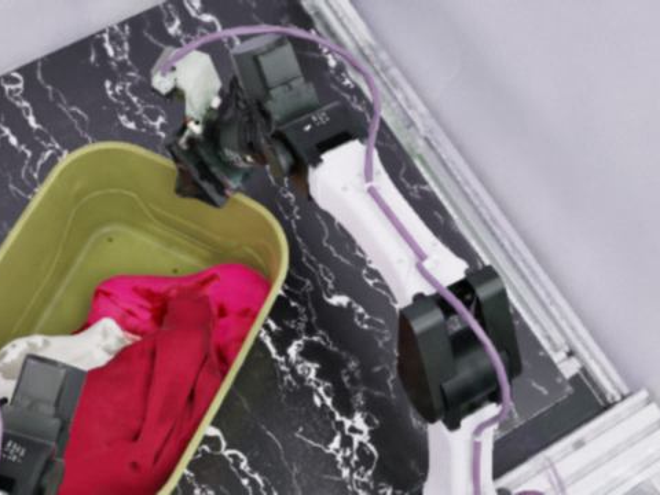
The surface at (422, 296) or the surface at (607, 252), which one's closer?
the surface at (422, 296)
From where this photo was taken, how far away is the surface at (337, 296)?
roughly 5.2 feet
Nearer to camera: the surface at (277, 96), or the surface at (216, 301)?
the surface at (277, 96)
Is it the case that the surface at (432, 299) lies farther from the camera than the surface at (172, 25)? Return a boolean.
false
Estimate how far the surface at (432, 299) lies from the surface at (216, 301) in the physical scene.
roughly 1.4 feet
what is distance between the surface at (277, 96) and the surface at (172, 25)
roughly 1.7 feet
